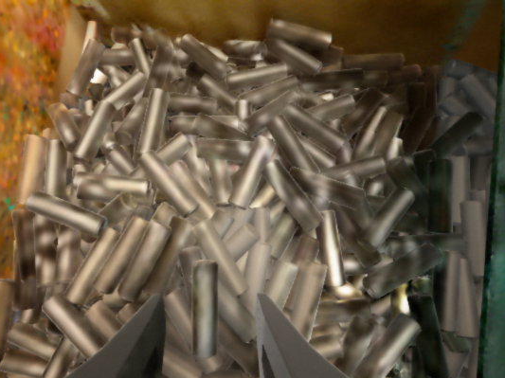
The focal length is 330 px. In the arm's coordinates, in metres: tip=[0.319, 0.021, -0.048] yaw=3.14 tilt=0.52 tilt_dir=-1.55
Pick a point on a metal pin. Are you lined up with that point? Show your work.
Metal pin: pixel (59, 214)
Spot straight below the gripper: (211, 301)
Gap right in the picture ≈ -0.064 m
Gap up in the picture ≈ 0.032 m
Picture right, in the arm's axes = (cos(yaw), sin(yaw)) = (cos(3.14), sin(3.14)) = (-1.000, 0.002)
Picture up, in the arm's axes = (-sin(yaw), cos(yaw)) = (-0.002, -1.000)
Move = gap right × picture right + gap up × picture up = -0.064 × (-1.000, 0.002) + 0.032 × (-0.002, -1.000) = (0.064, -0.032) m
Goal = tip + move = (0.319, 0.021) + (0.064, -0.032) = (0.383, -0.011) m
Distance to move = √(0.064² + (-0.032)²) = 0.072 m
Lined up (within 0.02 m)? 0.072 ≥ 0.02, so no
